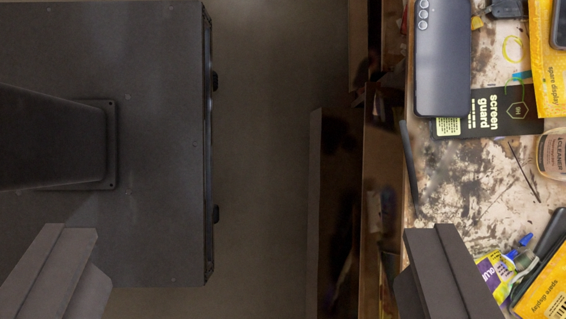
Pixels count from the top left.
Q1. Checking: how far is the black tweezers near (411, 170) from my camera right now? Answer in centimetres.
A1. Looks like 63.5 centimetres.

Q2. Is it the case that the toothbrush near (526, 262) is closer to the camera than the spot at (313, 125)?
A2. Yes

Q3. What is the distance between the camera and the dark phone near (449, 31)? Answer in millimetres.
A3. Around 630 millimetres.

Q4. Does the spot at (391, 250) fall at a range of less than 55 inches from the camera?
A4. Yes

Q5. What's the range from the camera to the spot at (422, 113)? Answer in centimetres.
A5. It's about 62.7 centimetres away.

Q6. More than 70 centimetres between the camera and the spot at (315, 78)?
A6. Yes

